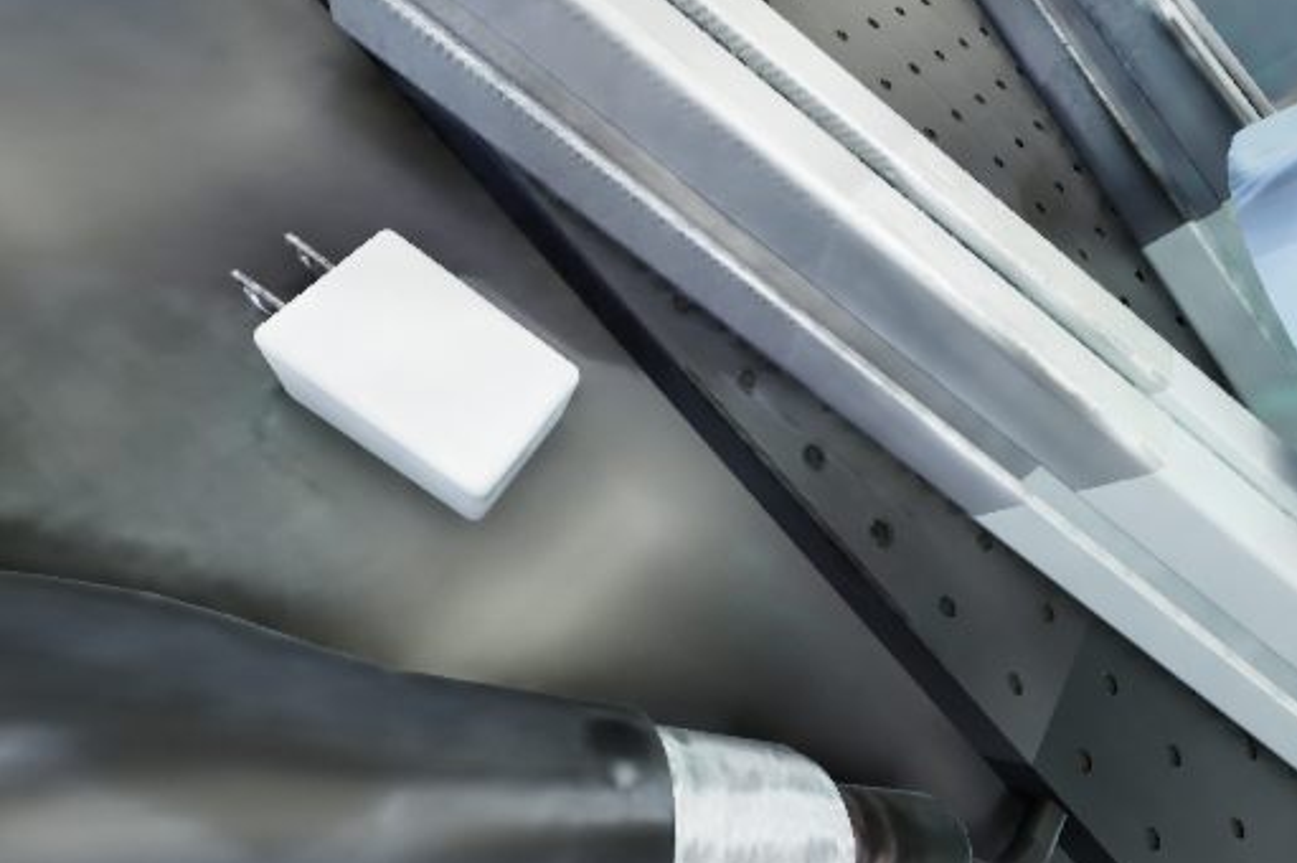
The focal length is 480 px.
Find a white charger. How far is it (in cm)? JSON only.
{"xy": [437, 349], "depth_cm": 8.9}
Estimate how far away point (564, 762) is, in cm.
6.6
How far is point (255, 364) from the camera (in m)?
0.100
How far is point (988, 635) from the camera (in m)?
0.123
